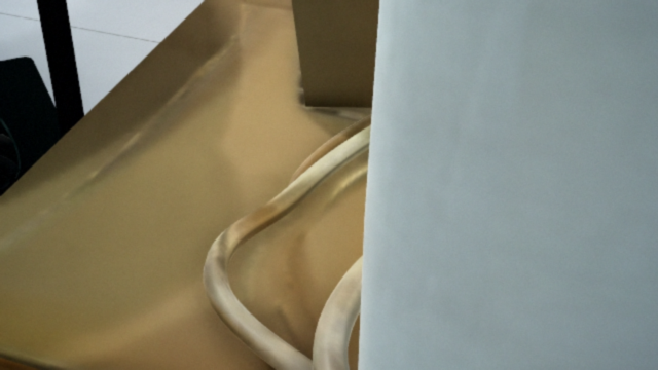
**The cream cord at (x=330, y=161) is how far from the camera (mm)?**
301 mm

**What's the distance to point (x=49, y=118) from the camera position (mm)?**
1588 mm

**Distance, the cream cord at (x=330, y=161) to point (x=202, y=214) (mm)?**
43 mm

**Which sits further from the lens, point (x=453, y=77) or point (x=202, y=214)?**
Point (x=202, y=214)

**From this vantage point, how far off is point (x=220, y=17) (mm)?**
394 mm

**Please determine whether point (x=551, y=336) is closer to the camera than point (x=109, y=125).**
Yes

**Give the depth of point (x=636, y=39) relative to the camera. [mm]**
122 mm

